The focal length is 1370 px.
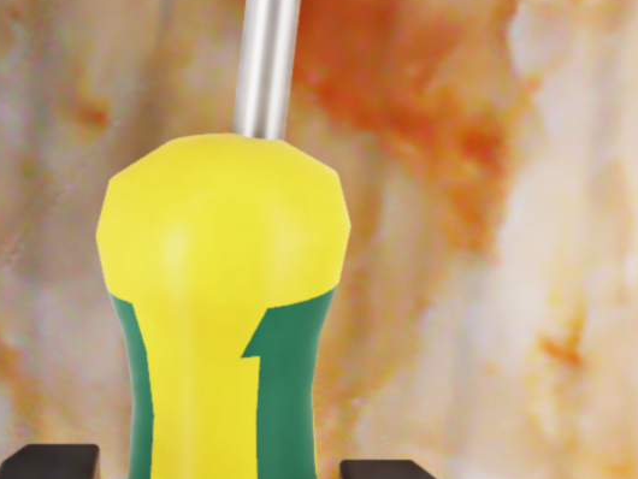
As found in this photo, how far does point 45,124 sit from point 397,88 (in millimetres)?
125

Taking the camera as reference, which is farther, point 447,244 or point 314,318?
point 447,244

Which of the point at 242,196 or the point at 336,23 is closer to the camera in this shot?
the point at 242,196

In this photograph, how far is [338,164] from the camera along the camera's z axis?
0.485 metres

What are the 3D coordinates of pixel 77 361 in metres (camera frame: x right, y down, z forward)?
(-0.089, 0.045, 0.498)

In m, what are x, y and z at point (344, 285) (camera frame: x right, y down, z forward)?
(0.009, 0.017, 0.495)

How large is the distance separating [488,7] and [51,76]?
0.503 feet

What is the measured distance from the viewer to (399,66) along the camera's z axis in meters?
0.478

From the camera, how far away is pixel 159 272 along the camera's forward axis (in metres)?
0.132

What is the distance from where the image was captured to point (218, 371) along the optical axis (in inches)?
5.38

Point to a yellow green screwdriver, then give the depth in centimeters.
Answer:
[249, 203], 13.1 centimeters

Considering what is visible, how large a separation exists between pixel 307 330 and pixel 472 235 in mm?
357

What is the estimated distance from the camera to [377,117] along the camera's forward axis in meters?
0.482

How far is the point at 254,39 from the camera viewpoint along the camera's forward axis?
140mm

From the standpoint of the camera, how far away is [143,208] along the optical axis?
0.133m

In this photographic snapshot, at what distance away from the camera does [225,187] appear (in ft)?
0.433

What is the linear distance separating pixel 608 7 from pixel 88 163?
188 millimetres
